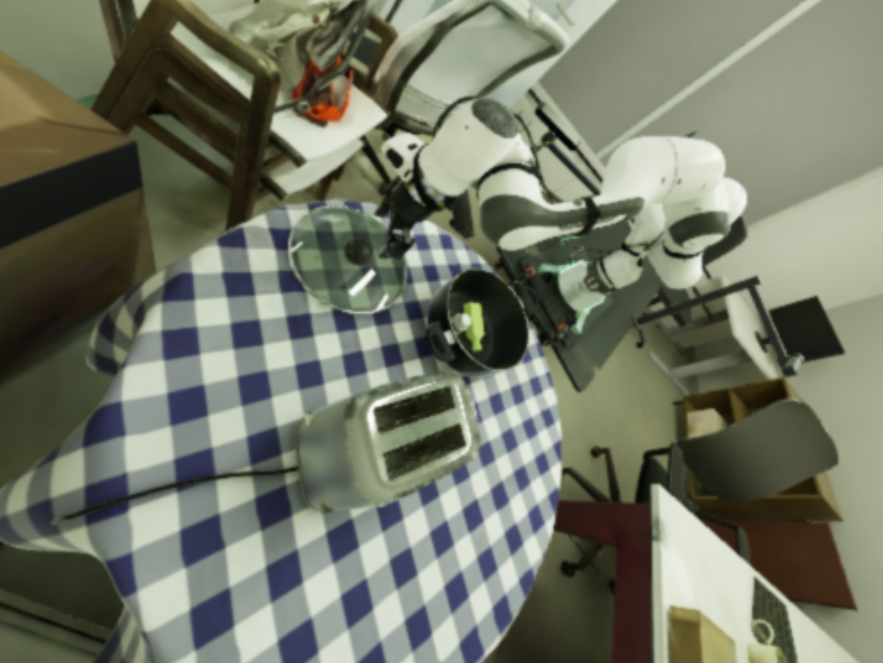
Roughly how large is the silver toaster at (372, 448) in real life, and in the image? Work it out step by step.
Real size ≈ 27.1 cm
Opposite edges: (299, 473), (476, 414)
Size in pixels = √((476 − 299)² + (473 − 414)²) = 187 px
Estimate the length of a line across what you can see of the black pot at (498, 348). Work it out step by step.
Real size ≈ 26.1 cm
Opposite edges: (465, 376), (491, 272)
Size in pixels = √((491 − 465)² + (376 − 272)²) = 107 px
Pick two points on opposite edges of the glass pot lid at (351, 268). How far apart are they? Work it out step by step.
Real size ≈ 24.6 cm
Opposite edges: (312, 209), (380, 311)
Size in pixels = √((380 − 312)² + (311 − 209)²) = 123 px
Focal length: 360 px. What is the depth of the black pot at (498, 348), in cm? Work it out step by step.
Depth = focal length × real size ÷ size in pixels = 360 × 26.1 ÷ 107 = 87.8 cm
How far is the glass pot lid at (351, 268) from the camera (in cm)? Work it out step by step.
Depth = focal length × real size ÷ size in pixels = 360 × 24.6 ÷ 123 = 72.0 cm
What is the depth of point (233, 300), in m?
0.59
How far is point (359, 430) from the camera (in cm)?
46.2
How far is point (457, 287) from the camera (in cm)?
91.6
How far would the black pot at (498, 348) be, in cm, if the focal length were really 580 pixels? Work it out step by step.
Depth = focal length × real size ÷ size in pixels = 580 × 26.1 ÷ 107 = 141.5 cm
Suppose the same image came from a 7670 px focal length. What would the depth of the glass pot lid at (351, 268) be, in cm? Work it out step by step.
Depth = focal length × real size ÷ size in pixels = 7670 × 24.6 ÷ 123 = 1534.0 cm
